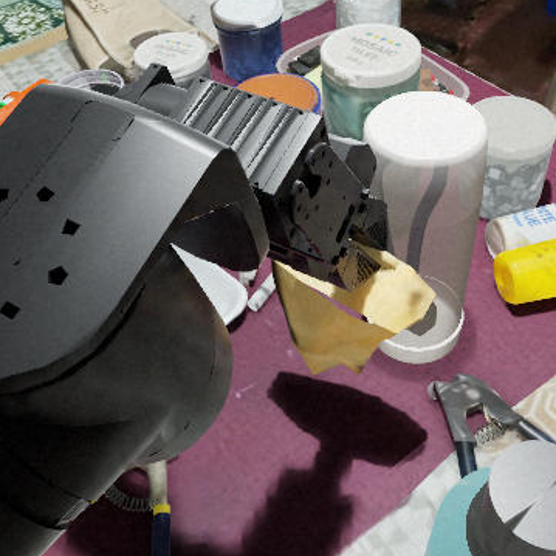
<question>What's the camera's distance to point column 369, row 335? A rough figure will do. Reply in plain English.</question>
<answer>Close to 21 in.</answer>
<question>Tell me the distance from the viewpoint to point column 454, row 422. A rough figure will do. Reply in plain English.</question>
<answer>Roughly 25 in from the viewpoint.</answer>
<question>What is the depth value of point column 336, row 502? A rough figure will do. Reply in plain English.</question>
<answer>24 in or so.</answer>
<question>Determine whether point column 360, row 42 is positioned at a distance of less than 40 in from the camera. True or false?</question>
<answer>True.</answer>
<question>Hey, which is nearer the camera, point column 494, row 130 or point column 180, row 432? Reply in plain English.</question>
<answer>Pretty sure it's point column 180, row 432.</answer>
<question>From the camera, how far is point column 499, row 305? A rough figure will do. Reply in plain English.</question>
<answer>29 in from the camera.</answer>
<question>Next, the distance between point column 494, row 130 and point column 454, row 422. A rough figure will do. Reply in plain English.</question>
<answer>Just about 13 in.</answer>
